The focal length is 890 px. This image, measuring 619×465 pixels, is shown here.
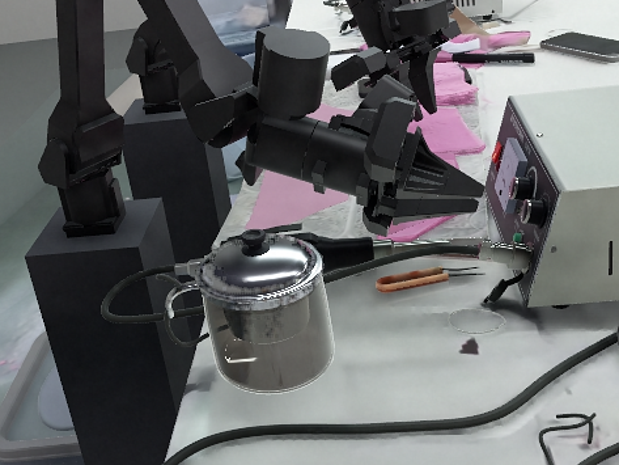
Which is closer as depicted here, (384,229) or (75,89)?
(384,229)

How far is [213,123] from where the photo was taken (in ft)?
2.655

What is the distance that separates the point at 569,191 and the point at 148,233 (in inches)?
21.06

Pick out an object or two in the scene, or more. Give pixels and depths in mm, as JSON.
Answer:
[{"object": "ultrasonic machine", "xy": [609, 185], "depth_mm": 738}, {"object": "glass tea pot", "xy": [278, 355], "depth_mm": 716}, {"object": "silver pot lid", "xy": [274, 260], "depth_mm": 715}]

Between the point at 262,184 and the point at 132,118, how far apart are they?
1.458 ft

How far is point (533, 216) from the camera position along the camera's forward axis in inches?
30.30

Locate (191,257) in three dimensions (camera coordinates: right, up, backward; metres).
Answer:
(-0.207, -0.044, -1.562)

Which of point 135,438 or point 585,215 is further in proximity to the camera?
point 135,438

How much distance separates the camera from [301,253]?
0.727m

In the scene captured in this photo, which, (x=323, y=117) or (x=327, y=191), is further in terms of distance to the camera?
(x=323, y=117)

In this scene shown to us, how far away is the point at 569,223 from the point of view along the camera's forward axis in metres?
0.752

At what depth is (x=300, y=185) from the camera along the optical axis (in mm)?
1106

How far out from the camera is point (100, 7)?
93.5cm

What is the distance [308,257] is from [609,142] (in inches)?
12.07

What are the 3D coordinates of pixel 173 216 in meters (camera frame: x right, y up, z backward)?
(-0.234, 0.027, -1.529)

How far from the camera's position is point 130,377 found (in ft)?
3.670

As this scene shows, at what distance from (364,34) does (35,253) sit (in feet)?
1.545

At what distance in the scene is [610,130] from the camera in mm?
846
